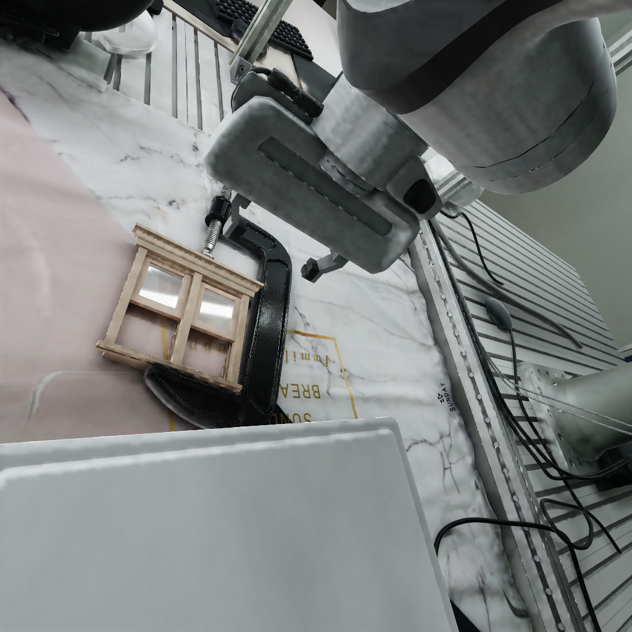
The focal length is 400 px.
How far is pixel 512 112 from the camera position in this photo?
0.189 meters

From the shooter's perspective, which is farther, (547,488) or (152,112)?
(547,488)

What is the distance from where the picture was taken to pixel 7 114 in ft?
1.353

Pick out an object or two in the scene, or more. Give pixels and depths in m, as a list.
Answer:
- keyboard [284,36]: 0.926 m
- black cable [460,521]: 0.560 m

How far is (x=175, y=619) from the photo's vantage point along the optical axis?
143 mm

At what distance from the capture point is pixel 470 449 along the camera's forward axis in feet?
2.200

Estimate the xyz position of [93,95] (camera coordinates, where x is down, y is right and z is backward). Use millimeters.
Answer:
(-275, -278, -498)

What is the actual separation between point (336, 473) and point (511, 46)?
21.1cm

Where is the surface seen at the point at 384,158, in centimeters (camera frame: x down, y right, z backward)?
(-11.8, 5.1, -29.7)

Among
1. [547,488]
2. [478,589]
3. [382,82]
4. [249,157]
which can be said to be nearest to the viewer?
[382,82]

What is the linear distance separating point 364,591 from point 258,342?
30.4cm

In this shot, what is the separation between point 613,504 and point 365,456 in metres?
0.855

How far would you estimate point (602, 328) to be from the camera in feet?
5.032

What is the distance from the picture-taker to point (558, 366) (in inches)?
38.26

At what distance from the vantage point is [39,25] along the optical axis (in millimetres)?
426

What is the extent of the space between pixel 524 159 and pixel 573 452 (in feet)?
2.358

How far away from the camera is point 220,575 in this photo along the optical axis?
0.159 m

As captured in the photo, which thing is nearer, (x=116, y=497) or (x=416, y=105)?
(x=116, y=497)
